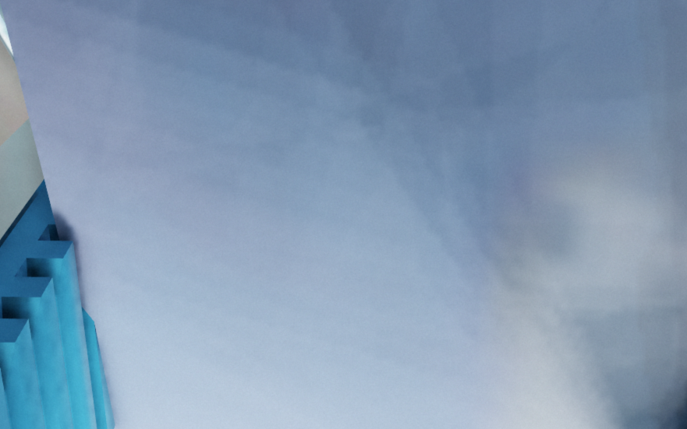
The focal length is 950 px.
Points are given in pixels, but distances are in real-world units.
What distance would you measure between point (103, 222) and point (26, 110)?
28.4 cm

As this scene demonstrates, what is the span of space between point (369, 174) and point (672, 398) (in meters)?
0.02

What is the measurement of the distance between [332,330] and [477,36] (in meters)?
0.02

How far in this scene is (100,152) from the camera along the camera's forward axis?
1.94 inches

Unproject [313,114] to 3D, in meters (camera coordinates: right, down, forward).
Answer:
(-0.001, -0.005, 0.044)

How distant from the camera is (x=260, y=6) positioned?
4.1 cm

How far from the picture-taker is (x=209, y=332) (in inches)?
2.17

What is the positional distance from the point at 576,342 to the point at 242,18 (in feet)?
0.07

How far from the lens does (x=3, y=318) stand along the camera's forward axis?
0.05m

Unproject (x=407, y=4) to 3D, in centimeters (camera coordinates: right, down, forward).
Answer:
(0.3, -0.9, 3.9)

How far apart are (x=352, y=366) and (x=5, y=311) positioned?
0.061 ft

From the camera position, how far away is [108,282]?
55 mm

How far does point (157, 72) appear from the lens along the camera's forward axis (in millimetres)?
45

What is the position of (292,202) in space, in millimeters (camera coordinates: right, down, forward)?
(-3, -1, 47)

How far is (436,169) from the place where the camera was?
43 millimetres

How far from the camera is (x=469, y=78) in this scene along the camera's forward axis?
4.0 centimetres

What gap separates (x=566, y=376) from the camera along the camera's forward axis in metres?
0.05
